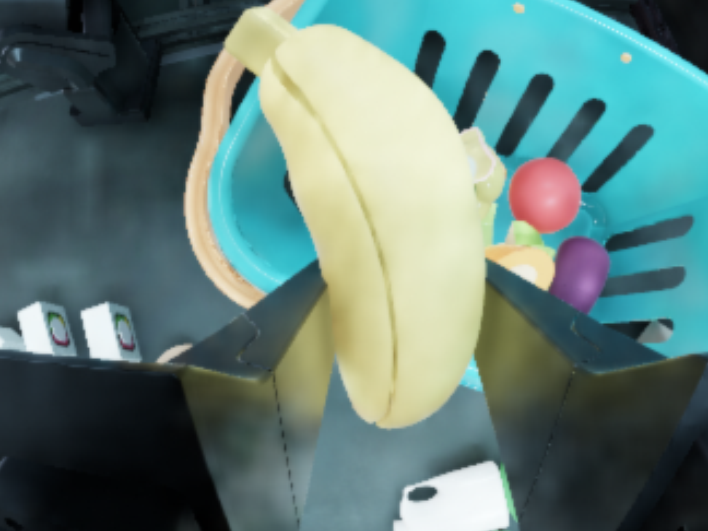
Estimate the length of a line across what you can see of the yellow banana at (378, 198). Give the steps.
True size ≈ 2.9 cm
Edge pixels: (307, 224), (469, 167)
Apparent size = √((469 - 307)² + (224 - 167)²) = 172 px
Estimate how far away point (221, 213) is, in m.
0.172
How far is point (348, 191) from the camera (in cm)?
7.4
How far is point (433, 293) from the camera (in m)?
0.081
